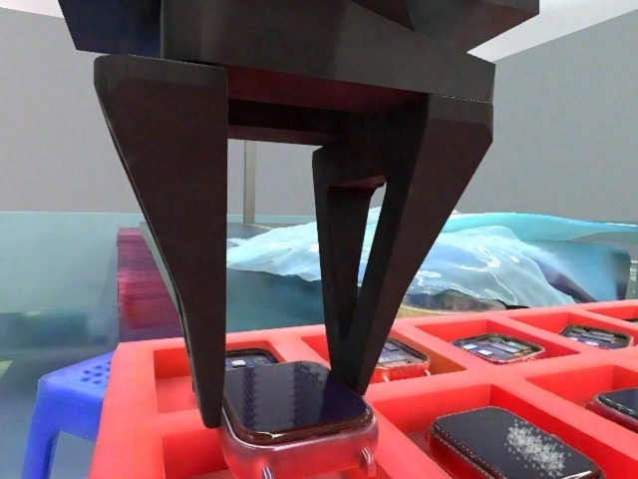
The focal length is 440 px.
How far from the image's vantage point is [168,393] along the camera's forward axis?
0.628 feet

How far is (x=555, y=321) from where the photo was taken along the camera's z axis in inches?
11.80

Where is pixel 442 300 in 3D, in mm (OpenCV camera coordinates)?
(110, 55, 395)

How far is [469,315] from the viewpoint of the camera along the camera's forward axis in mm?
284

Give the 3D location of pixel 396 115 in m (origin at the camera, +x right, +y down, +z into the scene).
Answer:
(0.018, -0.029, 0.104)

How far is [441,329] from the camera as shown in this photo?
0.265 meters

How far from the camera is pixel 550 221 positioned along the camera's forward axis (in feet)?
1.376

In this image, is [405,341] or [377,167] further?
[405,341]

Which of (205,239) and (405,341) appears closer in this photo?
(205,239)

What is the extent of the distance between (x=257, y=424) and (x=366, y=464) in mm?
25

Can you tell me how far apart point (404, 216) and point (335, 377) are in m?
0.051

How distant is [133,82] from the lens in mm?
68

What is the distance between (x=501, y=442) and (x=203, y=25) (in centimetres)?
13.7

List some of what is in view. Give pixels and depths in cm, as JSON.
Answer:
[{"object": "finished watch", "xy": [315, 406], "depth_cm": 10.4}]

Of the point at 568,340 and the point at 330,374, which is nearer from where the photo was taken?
the point at 330,374

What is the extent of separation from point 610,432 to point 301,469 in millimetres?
108

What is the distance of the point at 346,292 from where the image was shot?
13.1 cm

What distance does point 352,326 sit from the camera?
11.8cm
